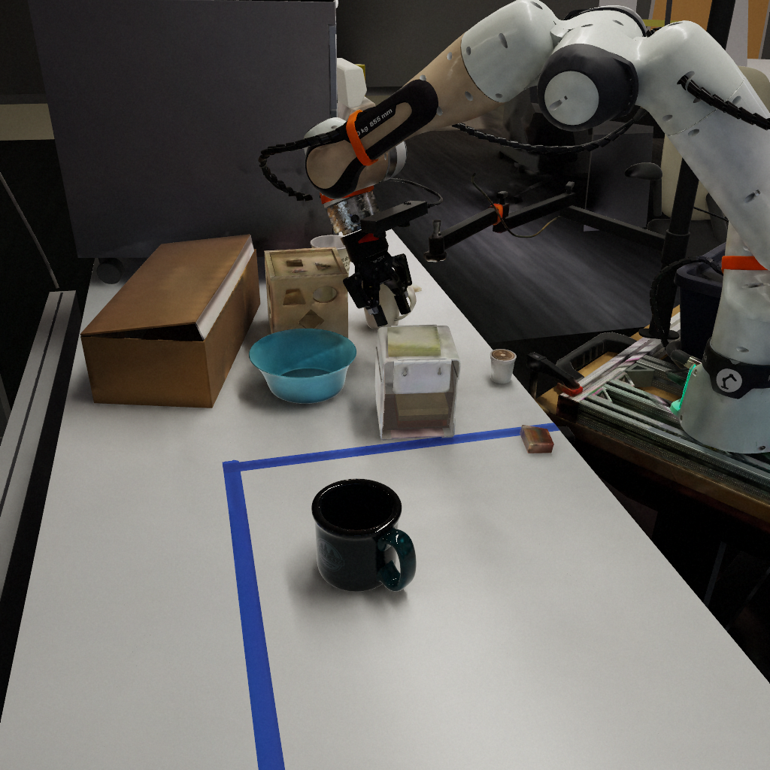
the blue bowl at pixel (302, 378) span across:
15.3 centimeters
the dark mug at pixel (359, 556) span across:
10.5 centimeters
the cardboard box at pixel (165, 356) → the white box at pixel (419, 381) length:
40.7 centimeters
